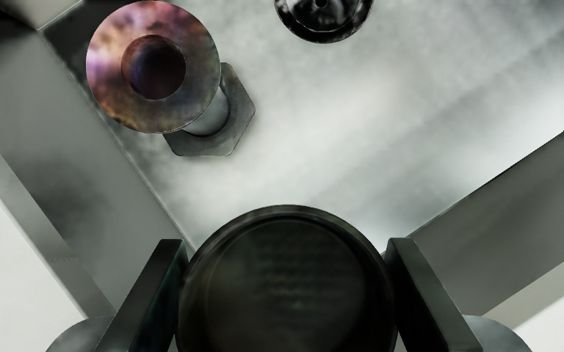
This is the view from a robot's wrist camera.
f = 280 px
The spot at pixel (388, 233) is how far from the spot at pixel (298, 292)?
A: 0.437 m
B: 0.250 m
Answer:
B
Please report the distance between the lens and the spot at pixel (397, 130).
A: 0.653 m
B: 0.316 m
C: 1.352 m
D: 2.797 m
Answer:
B
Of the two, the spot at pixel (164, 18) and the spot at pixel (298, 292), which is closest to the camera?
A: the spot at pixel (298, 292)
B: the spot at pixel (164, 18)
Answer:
A
